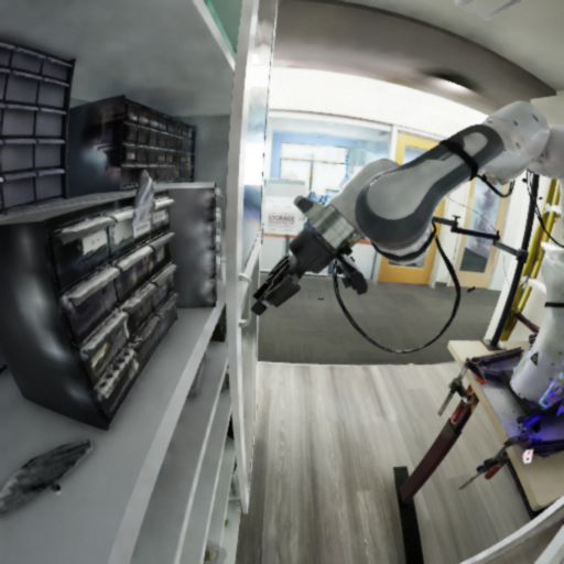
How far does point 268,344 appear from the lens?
7.534 feet

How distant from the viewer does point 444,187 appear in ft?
0.92

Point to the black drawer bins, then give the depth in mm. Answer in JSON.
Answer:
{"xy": [85, 271], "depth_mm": 177}

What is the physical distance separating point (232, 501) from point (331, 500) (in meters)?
0.48

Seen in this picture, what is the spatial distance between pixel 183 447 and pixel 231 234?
1.326 feet

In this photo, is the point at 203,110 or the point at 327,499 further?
the point at 327,499

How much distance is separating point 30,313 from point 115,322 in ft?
0.26

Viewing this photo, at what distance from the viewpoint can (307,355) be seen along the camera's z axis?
2187 mm

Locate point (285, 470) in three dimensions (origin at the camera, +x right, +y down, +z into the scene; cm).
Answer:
(2.0, 98.0, 121.0)

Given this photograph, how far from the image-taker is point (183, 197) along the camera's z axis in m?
0.37

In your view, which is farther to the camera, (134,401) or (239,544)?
(239,544)

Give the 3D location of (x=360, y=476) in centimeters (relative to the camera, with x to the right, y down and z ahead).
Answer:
(41.5, 102.4, 117.2)

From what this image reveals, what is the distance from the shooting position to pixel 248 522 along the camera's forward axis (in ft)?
3.01

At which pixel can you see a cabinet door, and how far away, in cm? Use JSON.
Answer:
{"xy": [237, 236], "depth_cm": 44.8}

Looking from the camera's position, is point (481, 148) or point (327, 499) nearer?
point (481, 148)

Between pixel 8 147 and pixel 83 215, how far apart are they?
0.22 meters

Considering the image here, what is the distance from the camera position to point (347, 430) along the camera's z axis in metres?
1.48

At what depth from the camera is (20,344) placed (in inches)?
6.46

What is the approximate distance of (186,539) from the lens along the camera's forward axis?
38.4cm
